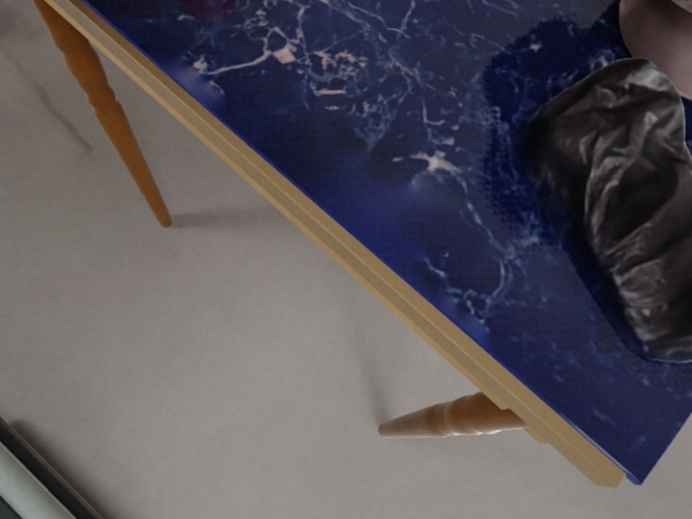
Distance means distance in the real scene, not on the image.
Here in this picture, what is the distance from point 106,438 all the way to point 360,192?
90.0 centimetres

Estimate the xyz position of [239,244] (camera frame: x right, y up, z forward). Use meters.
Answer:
(-0.255, 0.035, 1.198)

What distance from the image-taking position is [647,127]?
1.310 ft

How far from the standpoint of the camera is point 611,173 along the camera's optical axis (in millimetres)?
389

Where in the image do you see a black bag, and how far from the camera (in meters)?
[651,232], 0.394 meters

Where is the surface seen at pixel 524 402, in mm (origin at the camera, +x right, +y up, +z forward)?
(125, -102, 366)

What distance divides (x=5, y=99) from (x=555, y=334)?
1.42 meters

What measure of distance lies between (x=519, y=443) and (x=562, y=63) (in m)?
0.88

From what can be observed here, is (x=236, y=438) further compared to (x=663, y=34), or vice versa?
(x=236, y=438)

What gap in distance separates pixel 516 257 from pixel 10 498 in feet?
2.90

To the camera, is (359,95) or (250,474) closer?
(359,95)

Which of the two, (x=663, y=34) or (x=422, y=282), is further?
(x=663, y=34)

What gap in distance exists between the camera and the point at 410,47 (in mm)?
461

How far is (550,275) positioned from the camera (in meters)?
0.40

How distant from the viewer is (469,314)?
1.250 ft

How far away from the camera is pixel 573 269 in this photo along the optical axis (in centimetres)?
40.4

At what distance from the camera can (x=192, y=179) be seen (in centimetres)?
124.4

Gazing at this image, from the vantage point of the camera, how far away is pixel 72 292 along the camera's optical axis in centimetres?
111.0
